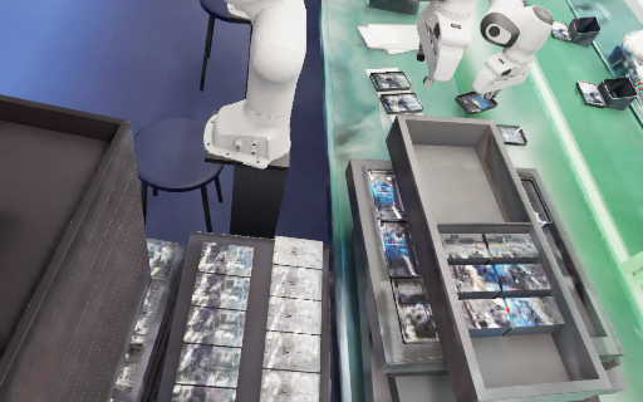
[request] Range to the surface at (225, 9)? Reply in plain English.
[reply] The camera sees the surface at (225, 9) at a depth of 2034 mm.
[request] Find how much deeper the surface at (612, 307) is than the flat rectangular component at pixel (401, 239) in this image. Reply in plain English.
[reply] Compared with the flat rectangular component at pixel (401, 239), the surface at (612, 307) is farther from the lens by 290 mm.
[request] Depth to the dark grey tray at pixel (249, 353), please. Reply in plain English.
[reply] The distance from the camera to the dark grey tray at pixel (249, 353) comes out to 859 mm.
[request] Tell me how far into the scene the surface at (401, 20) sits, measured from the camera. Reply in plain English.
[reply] The surface at (401, 20) sits 1724 mm from the camera.
